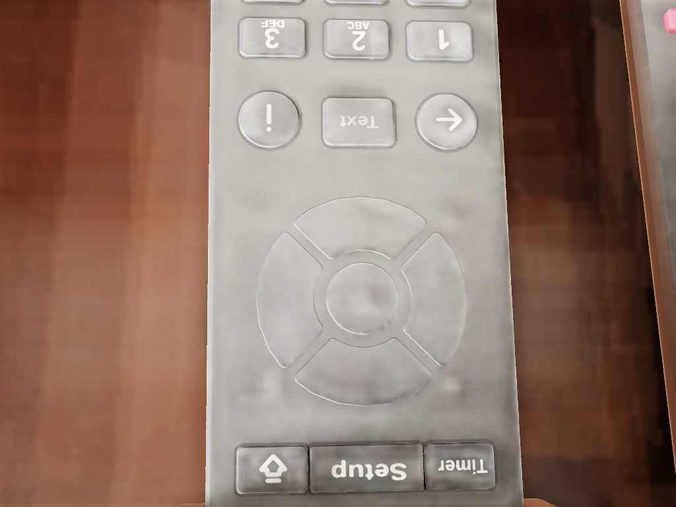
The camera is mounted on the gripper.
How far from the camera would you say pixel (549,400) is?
~0.136 m.
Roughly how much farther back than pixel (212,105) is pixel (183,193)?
~0.038 m.
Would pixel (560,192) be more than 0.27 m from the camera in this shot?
No.
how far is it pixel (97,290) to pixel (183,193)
~0.026 m.
